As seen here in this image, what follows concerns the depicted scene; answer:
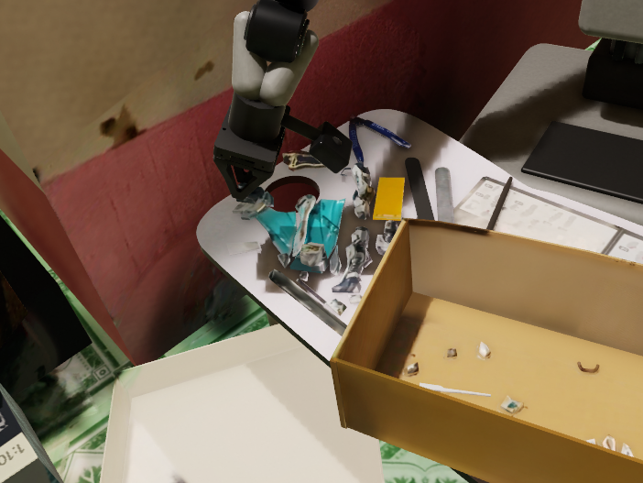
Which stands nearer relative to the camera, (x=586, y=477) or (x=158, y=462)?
(x=586, y=477)

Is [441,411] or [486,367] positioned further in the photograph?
[486,367]

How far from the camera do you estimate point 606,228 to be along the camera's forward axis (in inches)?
31.84

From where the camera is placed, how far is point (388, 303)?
683 millimetres

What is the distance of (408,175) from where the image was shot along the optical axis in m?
0.912

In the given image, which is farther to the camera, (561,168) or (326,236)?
(561,168)

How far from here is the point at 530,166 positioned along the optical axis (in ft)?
3.530

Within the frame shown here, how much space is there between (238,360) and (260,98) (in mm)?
508

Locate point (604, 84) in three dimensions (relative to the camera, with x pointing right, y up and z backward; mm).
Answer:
(496, 275, -1164)

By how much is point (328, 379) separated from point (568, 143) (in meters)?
0.562

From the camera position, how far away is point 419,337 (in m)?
0.718

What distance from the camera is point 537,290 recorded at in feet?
2.236

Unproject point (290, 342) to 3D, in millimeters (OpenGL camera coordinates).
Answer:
(-50, -162, -1036)

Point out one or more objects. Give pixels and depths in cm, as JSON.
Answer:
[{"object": "long black sanding stick", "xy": [413, 165], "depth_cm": 92.9}, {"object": "open brown cardboard box", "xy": [566, 290], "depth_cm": 66.6}]

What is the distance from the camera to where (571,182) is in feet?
3.418

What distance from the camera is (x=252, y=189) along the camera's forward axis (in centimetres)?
74.1

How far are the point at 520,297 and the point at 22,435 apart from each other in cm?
66.2

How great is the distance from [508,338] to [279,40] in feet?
1.286
